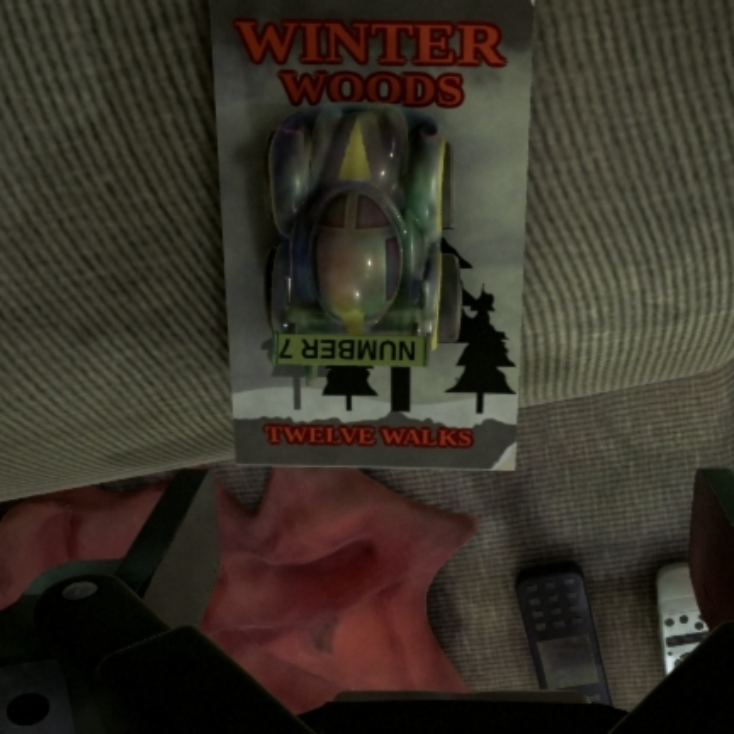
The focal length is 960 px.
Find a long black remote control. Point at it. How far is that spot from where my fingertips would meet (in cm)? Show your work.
Where the fingertips would meet: at (453, 489), depth ≈ 18.6 cm
Long black remote control: at (554, 588), depth ≈ 72.2 cm
Forward = object depth - fingertip depth = 72.2 - 18.6 = 53.6 cm
Right of the fingertips ≈ 8.2 cm
Down from the fingertips ≈ 14.3 cm
Total distance = √(forward² + right² + down²) = √(53.6² + 8.2² + 14.3²) = 56.1 cm
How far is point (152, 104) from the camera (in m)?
0.351
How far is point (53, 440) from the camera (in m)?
0.421
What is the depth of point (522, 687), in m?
0.781
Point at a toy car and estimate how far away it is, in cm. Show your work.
Position in the image: (381, 282)
Edge pixels: (351, 102), (366, 365)
Size in the image = √((366 - 351)² + (365 - 102)²) = 263 px
True size ≈ 8.3 cm
Depth = focal length × true size / size in the image = 960 × 8.3 / 263 = 30.3 cm
